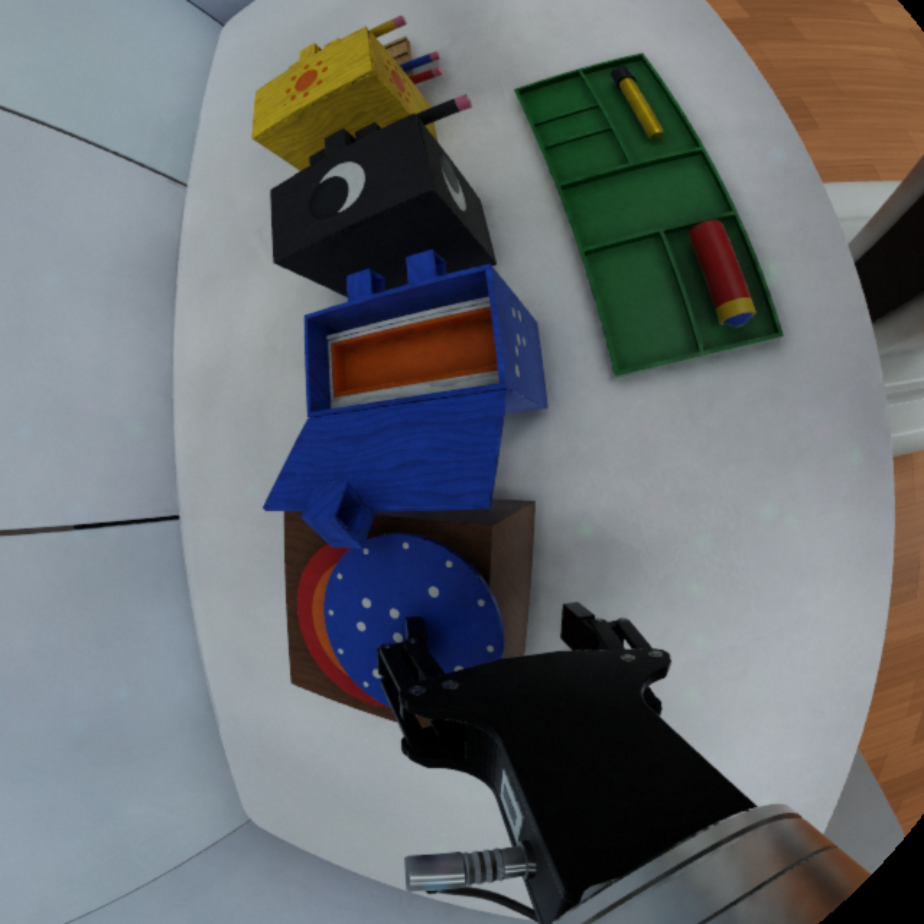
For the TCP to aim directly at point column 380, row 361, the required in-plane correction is 2.0 inches to the left and 5.0 inches up.
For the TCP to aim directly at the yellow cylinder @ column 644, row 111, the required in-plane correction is 4.6 inches to the right and 11.8 inches up.
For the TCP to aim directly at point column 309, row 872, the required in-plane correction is 5.5 inches to the left and 15.6 inches down.
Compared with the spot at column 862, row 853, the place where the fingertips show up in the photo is higher.
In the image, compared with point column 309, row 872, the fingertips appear higher.
